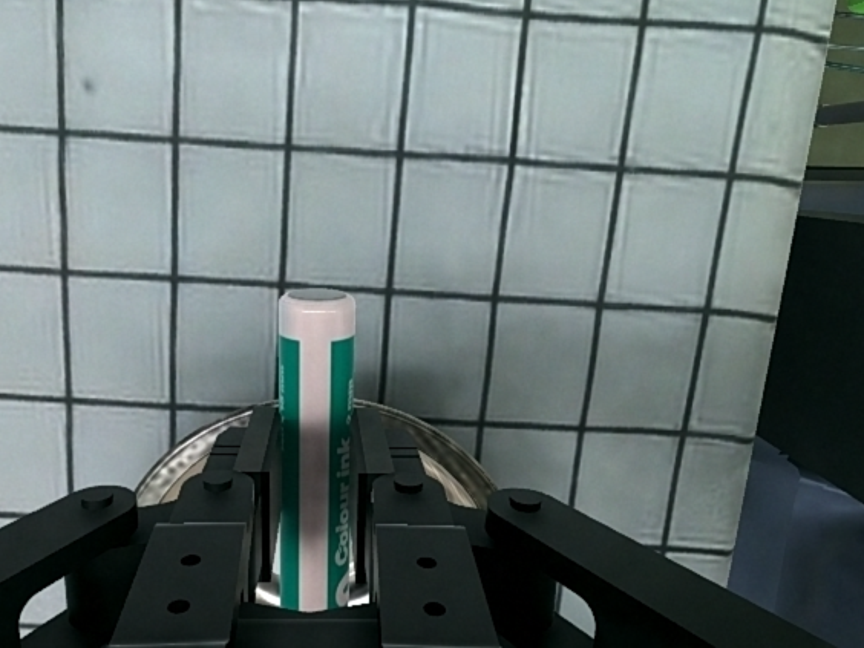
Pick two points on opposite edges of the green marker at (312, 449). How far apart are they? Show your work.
Actual size ≈ 1.5 cm
Endpoints: (282, 449), (349, 449)
Size in pixels = 349 - 282 = 67 px
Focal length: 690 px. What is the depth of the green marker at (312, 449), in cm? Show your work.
Distance from the camera = focal length · actual size / size in pixels = 690 · 1.5 / 67 = 15.4 cm
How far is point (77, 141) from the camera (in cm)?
23.4
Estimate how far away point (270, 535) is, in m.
0.125
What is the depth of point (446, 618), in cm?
7.4
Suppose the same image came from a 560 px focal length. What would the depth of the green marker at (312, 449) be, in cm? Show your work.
Distance from the camera = focal length · actual size / size in pixels = 560 · 1.5 / 67 = 12.5 cm
